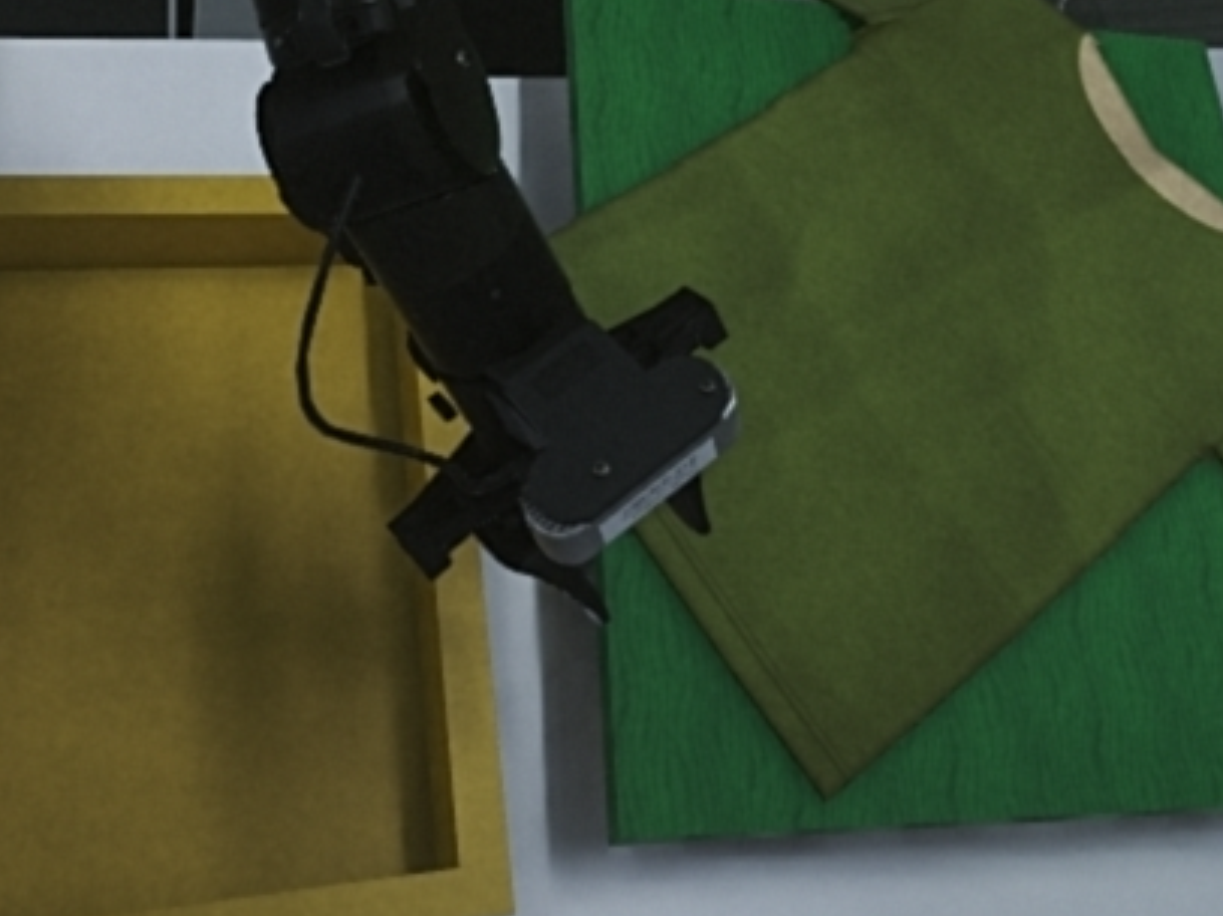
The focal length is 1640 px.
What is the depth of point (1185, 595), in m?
0.855
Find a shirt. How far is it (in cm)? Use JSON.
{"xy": [953, 405], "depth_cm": 86.3}
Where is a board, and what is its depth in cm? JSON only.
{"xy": [1064, 718], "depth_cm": 80.3}
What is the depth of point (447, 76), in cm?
50.7
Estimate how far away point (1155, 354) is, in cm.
91.7
